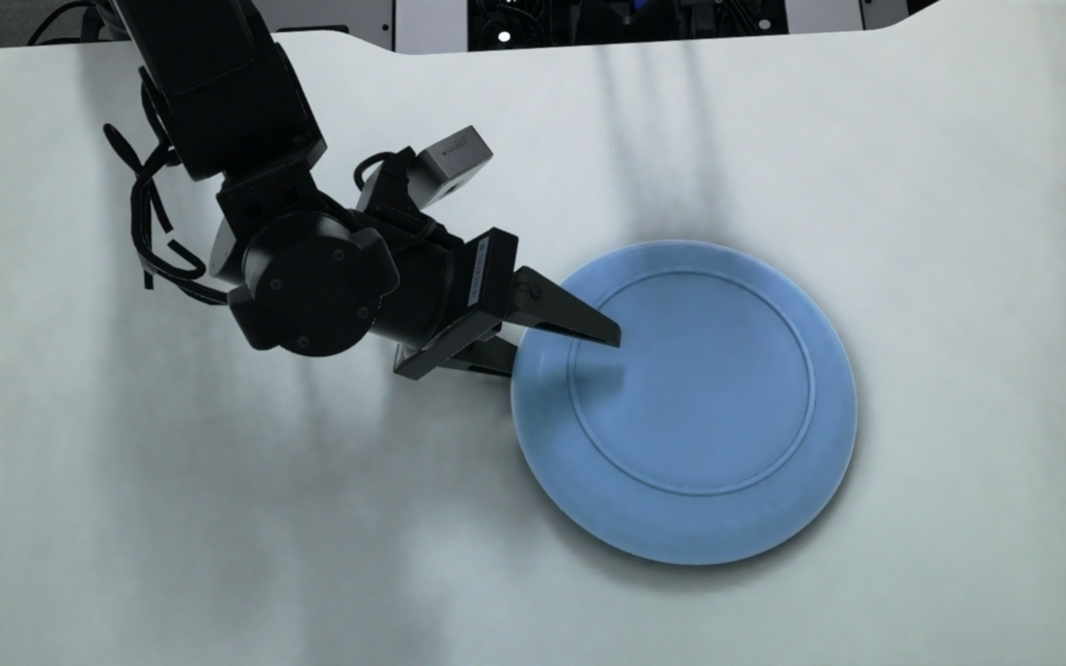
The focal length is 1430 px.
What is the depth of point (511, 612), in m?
0.773
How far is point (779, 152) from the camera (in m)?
0.892
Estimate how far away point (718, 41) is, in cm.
93.2
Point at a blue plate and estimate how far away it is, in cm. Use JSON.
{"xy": [658, 429], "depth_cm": 77.1}
